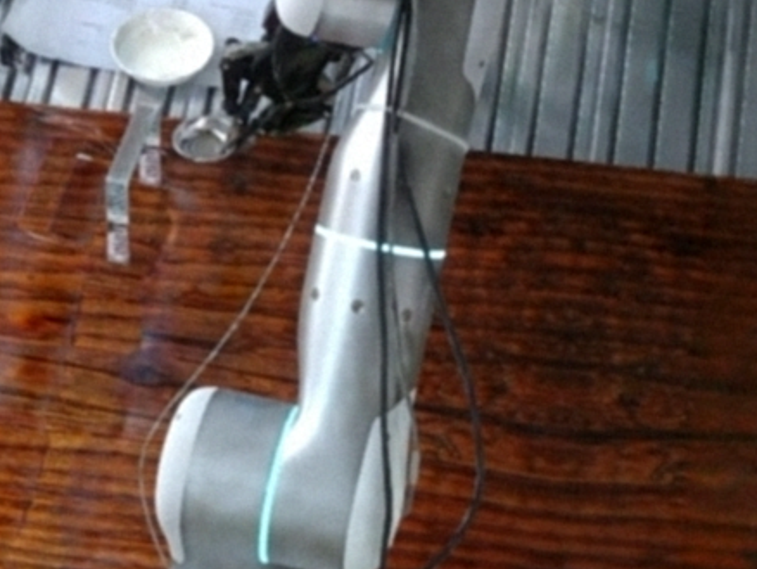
Estimate how far from the lens the small steel dish at (209, 134) is.
Approximately 3.64 m

Estimate how far from the lens the white bowl at (146, 52) is.
Approximately 3.75 m

For my lab report, what is the width of the white bowl at (146, 52)?
Approximately 0.10 m

